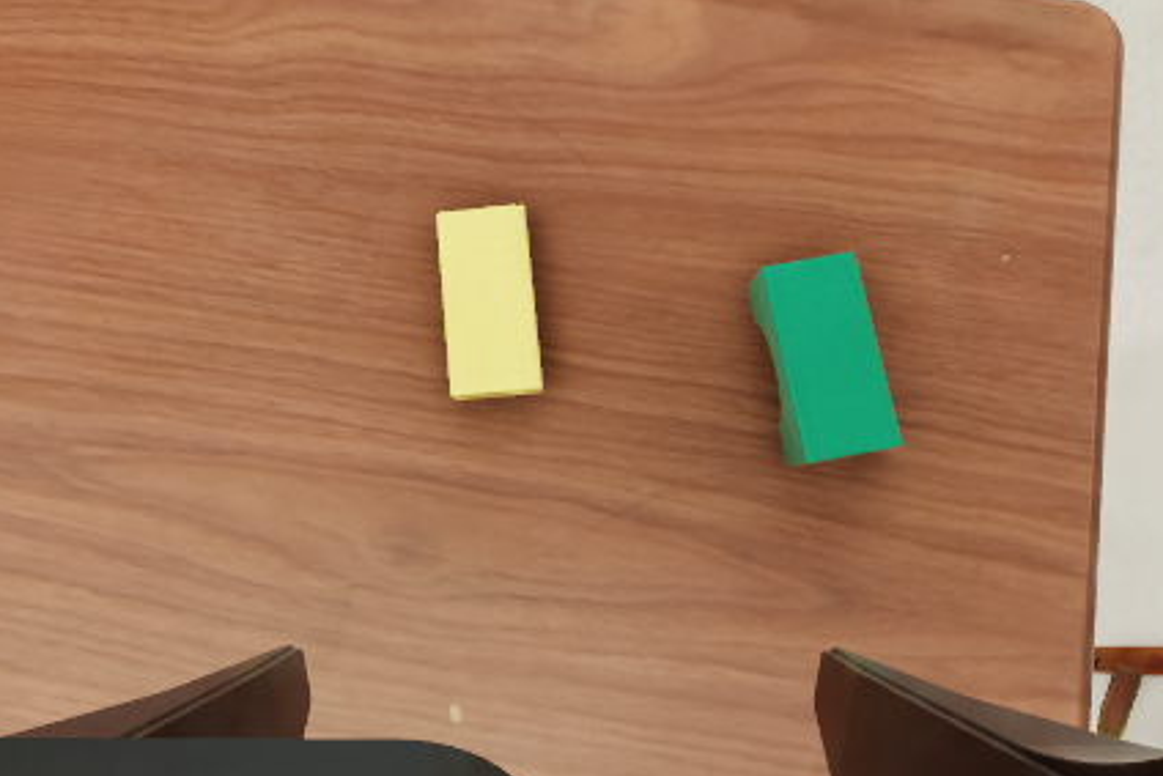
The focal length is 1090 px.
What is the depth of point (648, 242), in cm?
36.5
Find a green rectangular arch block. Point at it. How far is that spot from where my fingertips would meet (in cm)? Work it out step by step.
Where the fingertips would meet: pixel (561, 672), depth: about 15.6 cm
Green rectangular arch block: pixel (837, 423), depth: about 32.1 cm
Forward = object depth - fingertip depth = 32.1 - 15.6 = 16.5 cm
Right of the fingertips: about 8.5 cm
Down from the fingertips: about -1.1 cm
Total distance = sqrt(forward^2 + right^2 + down^2) = sqrt(16.5^2 + 8.5^2 + (-1.1)^2) = 18.6 cm
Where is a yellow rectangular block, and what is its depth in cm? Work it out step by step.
Position in the image: (506, 319)
Edges: (479, 208), (497, 397)
Span in the image = sqrt((497 - 479)^2 + (397 - 208)^2) = 190 px
Actual span: about 6.1 cm
Distance = focal length * actual span / span in the image = 1090 * 6.1 / 190 = 35.0 cm
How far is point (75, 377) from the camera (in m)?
0.359
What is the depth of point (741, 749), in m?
0.329
